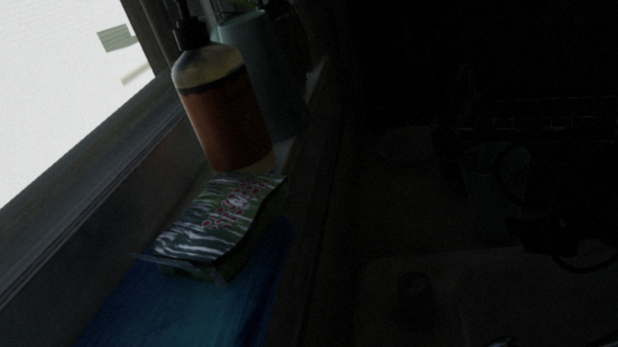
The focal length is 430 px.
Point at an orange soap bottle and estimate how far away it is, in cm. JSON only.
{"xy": [215, 100], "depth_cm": 36.5}
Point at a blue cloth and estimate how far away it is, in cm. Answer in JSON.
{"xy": [160, 334], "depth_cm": 26.9}
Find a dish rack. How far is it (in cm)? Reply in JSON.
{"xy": [444, 129], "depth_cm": 67.2}
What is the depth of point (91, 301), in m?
0.30
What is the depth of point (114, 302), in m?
0.30
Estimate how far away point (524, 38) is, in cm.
89.9
